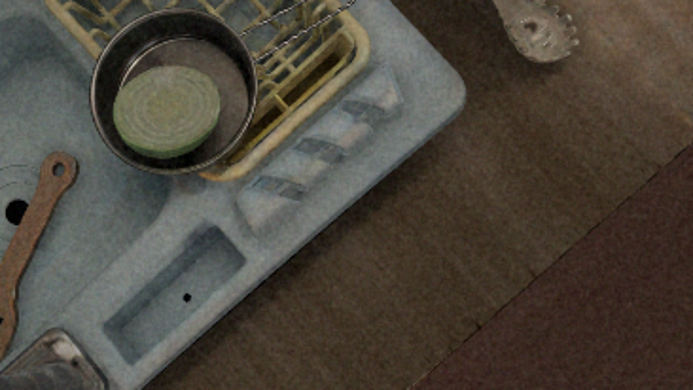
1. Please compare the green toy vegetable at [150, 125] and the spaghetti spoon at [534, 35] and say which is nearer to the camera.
the green toy vegetable
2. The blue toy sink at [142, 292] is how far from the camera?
approx. 55.3 centimeters
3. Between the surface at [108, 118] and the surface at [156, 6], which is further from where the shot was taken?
the surface at [156, 6]
